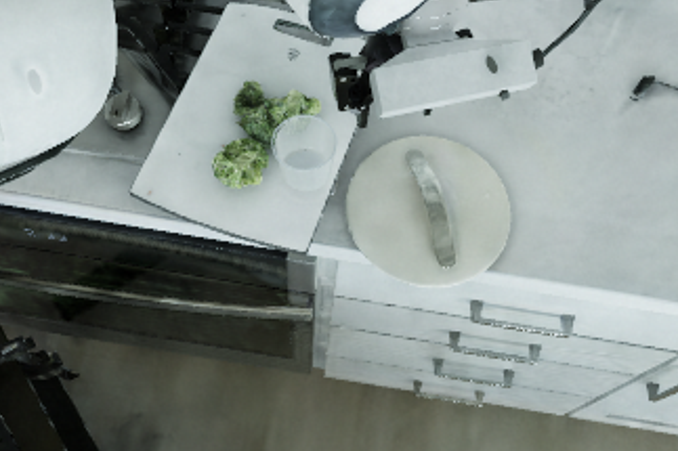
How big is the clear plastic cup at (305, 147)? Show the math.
Actual span ≈ 8.3 cm
Opposite edges: (305, 115), (305, 190)
Apparent span = 190 − 115 = 75 px
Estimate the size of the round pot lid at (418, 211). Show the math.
Actual span ≈ 19.9 cm
Opposite edges: (346, 211), (510, 211)
Apparent span = 510 − 346 = 164 px
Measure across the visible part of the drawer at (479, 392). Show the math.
Actual span ≈ 52.9 cm
Opposite edges: (325, 368), (575, 408)
Apparent span = √((575 − 325)² + (408 − 368)²) = 253 px
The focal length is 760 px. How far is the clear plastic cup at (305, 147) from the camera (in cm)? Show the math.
Distance = focal length × actual span / apparent span = 760 × 8.3 / 75 = 84.1 cm
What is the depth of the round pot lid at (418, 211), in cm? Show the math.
Distance = focal length × actual span / apparent span = 760 × 19.9 / 164 = 92.2 cm
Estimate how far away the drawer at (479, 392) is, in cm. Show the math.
Distance = focal length × actual span / apparent span = 760 × 52.9 / 253 = 158.9 cm
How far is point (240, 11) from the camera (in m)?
0.959
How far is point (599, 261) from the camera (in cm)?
91.8
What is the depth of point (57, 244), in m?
1.062
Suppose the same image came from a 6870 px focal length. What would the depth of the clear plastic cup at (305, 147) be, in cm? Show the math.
Distance = focal length × actual span / apparent span = 6870 × 8.3 / 75 = 760.3 cm
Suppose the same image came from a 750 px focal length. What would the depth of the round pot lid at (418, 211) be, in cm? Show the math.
Distance = focal length × actual span / apparent span = 750 × 19.9 / 164 = 91.0 cm
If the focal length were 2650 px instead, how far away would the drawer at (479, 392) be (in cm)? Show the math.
Distance = focal length × actual span / apparent span = 2650 × 52.9 / 253 = 554.1 cm
